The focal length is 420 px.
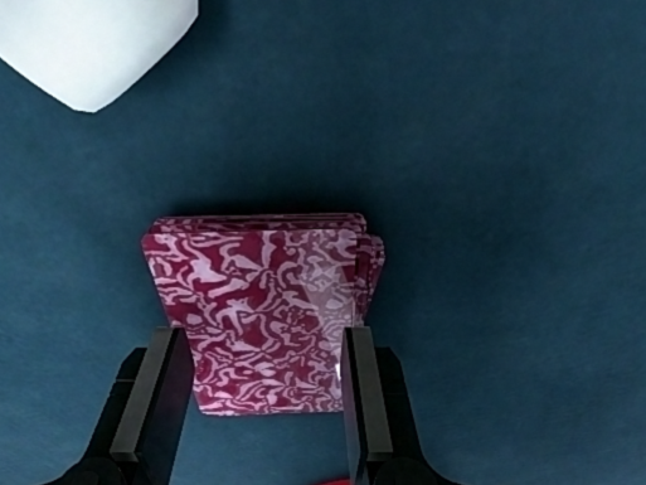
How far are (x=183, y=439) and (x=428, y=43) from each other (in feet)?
0.645

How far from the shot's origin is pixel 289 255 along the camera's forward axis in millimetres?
114

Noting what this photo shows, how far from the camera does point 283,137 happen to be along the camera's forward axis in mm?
114

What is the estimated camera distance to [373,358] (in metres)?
0.100

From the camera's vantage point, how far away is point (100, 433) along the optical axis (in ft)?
0.276

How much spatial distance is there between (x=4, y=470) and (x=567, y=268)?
29.4 cm

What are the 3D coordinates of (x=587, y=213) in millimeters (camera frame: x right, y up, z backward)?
(78, 7, -132)

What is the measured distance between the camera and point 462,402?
0.187m

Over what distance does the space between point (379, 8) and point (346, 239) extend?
5.1cm

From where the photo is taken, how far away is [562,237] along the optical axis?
0.136m

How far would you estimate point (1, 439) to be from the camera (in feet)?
0.628

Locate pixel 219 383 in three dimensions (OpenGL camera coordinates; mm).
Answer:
(-38, -53, -146)

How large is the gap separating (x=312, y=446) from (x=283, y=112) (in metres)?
0.169

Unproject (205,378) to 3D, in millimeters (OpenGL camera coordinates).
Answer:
(-43, -50, -144)

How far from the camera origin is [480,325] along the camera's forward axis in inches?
6.21

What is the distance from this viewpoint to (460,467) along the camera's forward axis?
0.225m

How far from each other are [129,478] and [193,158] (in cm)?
7.9

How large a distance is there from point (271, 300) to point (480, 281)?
0.237 ft
